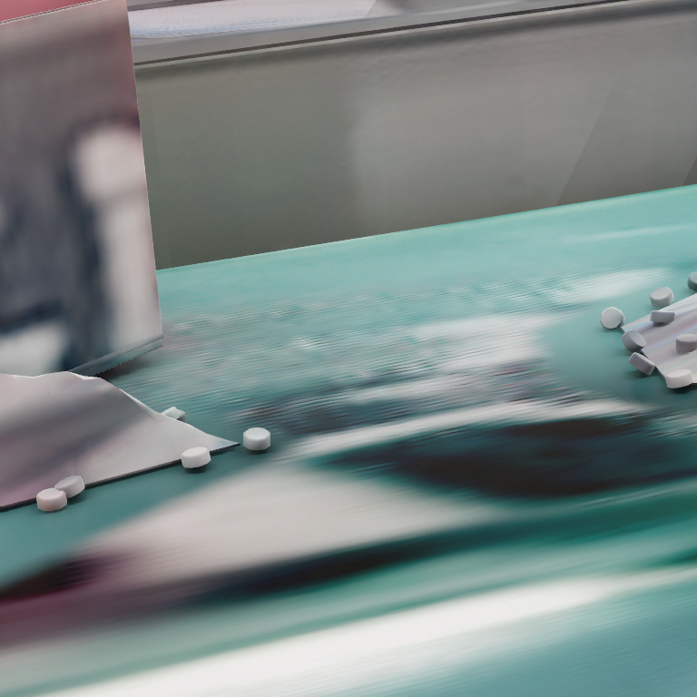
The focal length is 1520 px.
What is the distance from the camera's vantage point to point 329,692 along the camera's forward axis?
23.3 centimetres

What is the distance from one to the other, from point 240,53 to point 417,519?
2.349 feet

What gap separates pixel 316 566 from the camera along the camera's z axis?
27.2 cm

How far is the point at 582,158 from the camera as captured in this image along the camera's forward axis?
1.048 m

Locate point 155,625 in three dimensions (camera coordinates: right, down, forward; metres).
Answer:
(-0.033, 0.047, 0.256)

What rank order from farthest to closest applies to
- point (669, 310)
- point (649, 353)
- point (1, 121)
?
1. point (669, 310)
2. point (649, 353)
3. point (1, 121)

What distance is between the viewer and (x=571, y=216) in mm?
484

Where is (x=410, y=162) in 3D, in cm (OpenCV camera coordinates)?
(4.1, -12.3, 100.9)

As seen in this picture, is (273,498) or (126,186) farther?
(126,186)

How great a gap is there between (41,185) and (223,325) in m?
0.077

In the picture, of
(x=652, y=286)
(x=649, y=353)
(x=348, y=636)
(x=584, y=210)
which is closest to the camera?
(x=348, y=636)

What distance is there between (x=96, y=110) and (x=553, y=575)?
0.161 meters

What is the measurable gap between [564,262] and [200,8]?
81.2 cm

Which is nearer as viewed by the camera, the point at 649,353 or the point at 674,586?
the point at 674,586

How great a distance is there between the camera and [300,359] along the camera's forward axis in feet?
1.233

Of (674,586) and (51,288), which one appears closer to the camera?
(674,586)

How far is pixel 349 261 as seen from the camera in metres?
0.454

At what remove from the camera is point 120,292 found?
1.205ft

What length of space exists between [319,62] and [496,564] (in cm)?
73.7

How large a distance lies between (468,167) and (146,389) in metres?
0.685

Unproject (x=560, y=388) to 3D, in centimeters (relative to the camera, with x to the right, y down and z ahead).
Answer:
(4.8, 0.9, 34.4)

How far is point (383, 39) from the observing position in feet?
3.210

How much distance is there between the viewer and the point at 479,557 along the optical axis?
0.270 metres
